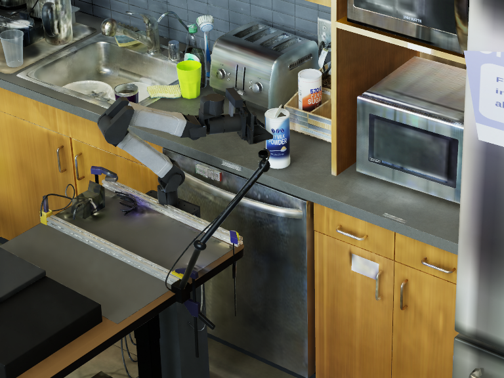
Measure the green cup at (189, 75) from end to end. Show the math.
True size ≈ 13.6 cm
Edge pixels: (189, 60), (189, 99)
Size in pixels = 99 − 60 = 39 px
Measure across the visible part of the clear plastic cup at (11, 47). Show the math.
True size ≈ 13.7 cm
Edge pixels: (11, 29), (11, 66)
Size in pixels = 66 − 29 = 37 px
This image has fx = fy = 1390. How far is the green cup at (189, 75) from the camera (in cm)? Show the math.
Distance = focal length × true size ÷ size in pixels = 1390 × 13.6 ÷ 39 = 484.7 cm
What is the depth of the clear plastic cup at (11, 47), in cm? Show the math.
Distance = focal length × true size ÷ size in pixels = 1390 × 13.7 ÷ 37 = 514.7 cm
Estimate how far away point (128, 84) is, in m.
4.874
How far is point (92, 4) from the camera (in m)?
5.450
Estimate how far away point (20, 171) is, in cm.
521.3
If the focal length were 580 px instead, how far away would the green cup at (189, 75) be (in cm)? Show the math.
Distance = focal length × true size ÷ size in pixels = 580 × 13.6 ÷ 39 = 202.3 cm
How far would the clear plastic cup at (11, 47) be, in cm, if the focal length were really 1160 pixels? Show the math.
Distance = focal length × true size ÷ size in pixels = 1160 × 13.7 ÷ 37 = 429.5 cm
